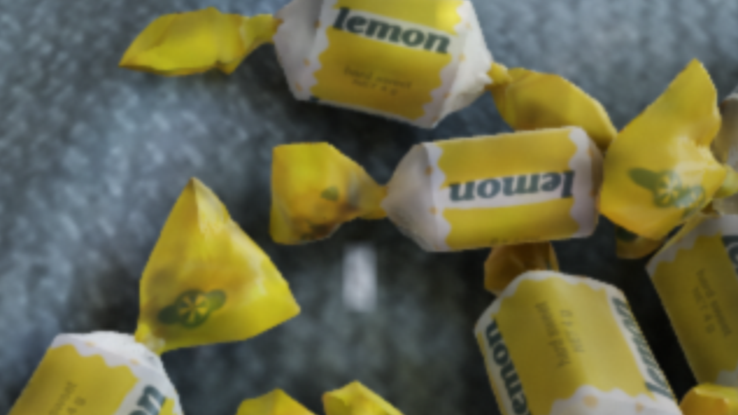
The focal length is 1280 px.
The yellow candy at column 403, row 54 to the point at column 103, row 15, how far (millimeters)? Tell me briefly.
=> Roughly 41 mm.
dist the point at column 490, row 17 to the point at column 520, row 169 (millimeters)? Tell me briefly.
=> Roughly 43 mm in a straight line.
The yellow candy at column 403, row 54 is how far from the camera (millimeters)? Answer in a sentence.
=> Its depth is about 152 mm.
